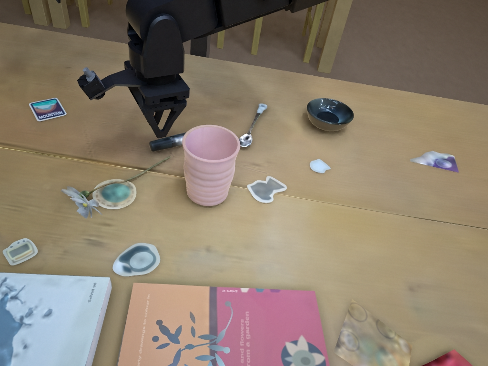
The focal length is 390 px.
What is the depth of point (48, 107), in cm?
71.1
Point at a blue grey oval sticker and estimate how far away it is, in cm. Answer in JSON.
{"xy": [145, 263], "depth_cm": 51.1}
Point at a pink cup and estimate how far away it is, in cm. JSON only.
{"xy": [205, 143], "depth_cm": 58.5}
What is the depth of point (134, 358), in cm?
41.1
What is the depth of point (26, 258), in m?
0.494
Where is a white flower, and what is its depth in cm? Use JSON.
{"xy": [82, 201], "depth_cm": 54.8}
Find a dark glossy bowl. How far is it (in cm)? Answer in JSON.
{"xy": [323, 110], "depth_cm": 79.3}
